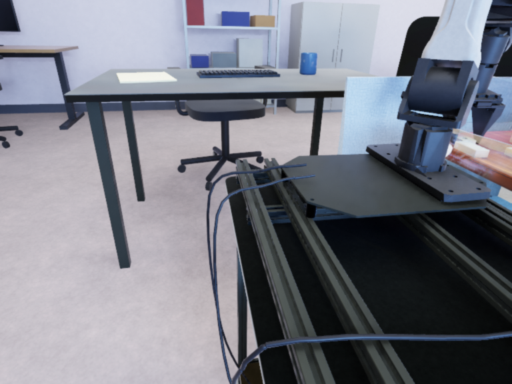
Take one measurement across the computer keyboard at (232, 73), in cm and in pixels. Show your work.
True size ≈ 36.3 cm
Edges: (196, 74), (278, 73)
Size in pixels = √((278 - 196)² + (74 - 73)²) = 82 px
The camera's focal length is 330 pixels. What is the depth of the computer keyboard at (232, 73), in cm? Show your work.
Distance from the camera = focal length · true size / size in pixels = 330 · 36.3 / 82 = 146.1 cm
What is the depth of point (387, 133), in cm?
92.9
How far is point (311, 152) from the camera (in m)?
2.00
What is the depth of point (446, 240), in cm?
36.6
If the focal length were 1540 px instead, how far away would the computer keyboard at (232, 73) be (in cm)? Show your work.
Distance from the camera = focal length · true size / size in pixels = 1540 · 36.3 / 82 = 681.7 cm
